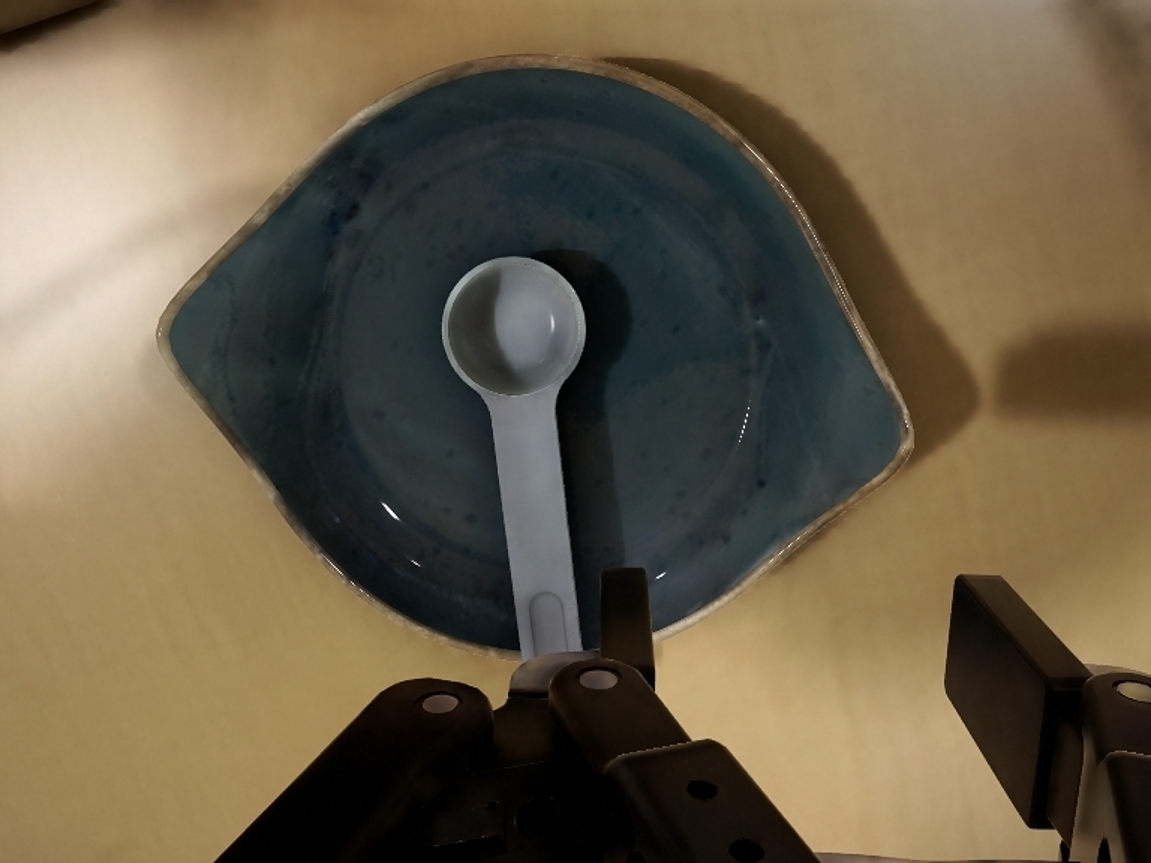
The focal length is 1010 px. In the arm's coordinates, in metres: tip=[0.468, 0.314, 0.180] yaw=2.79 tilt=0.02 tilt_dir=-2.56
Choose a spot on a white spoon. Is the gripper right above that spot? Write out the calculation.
White spoon: pixel (489, 330)
Going straight down, the gripper lands at: (700, 412)
Gap right in the image ≈ -0.068 m
Gap up in the image ≈ 0.026 m
Image right, in the arm's axes = (cos(yaw), sin(yaw)) = (cos(2.79), sin(2.79)) = (-0.939, 0.344)
Image up, in the arm's axes = (-sin(yaw), cos(yaw)) = (-0.344, -0.939)
Move = gap right × image right + gap up × image up = -0.068 × (-0.939, 0.344) + 0.026 × (-0.344, -0.939) = (0.055, -0.048) m
Target = tip + move = (0.468, 0.314) + (0.055, -0.048) = (0.523, 0.266) m
Length of the move = √(0.055² + (-0.048)²) = 0.073 m
Lined up (within 0.02 m)? 0.073 ≥ 0.02, so no
